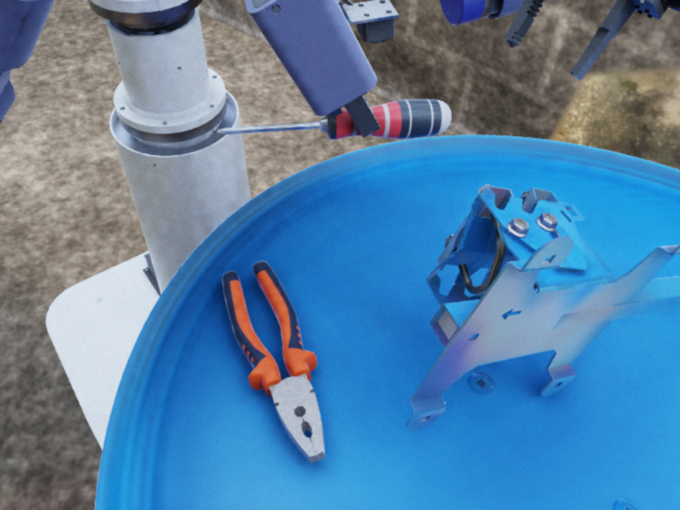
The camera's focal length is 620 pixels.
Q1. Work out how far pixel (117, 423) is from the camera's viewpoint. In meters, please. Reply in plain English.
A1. Its depth is about 0.411 m.

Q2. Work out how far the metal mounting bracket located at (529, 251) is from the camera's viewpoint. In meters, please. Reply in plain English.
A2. Its depth is about 0.339 m.

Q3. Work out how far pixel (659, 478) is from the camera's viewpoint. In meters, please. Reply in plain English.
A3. Its depth is about 0.395 m.

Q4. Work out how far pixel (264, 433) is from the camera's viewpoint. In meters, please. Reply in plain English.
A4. Its depth is about 0.414 m.

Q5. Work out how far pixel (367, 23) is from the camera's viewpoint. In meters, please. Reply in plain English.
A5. Its depth is about 0.435 m.

